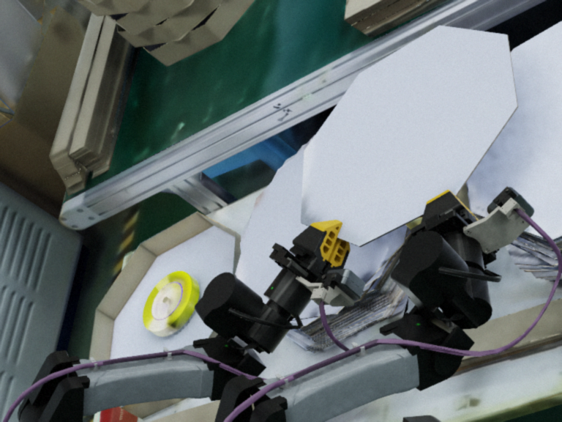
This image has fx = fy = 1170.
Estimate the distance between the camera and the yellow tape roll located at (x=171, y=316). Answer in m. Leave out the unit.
2.09
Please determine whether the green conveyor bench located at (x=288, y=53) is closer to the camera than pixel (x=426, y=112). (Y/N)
N
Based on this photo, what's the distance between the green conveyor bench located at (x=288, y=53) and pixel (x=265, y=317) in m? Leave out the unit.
0.63
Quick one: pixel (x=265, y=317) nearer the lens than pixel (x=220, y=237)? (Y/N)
Y
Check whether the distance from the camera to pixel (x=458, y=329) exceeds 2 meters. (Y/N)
N
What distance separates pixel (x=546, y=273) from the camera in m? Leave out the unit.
1.55
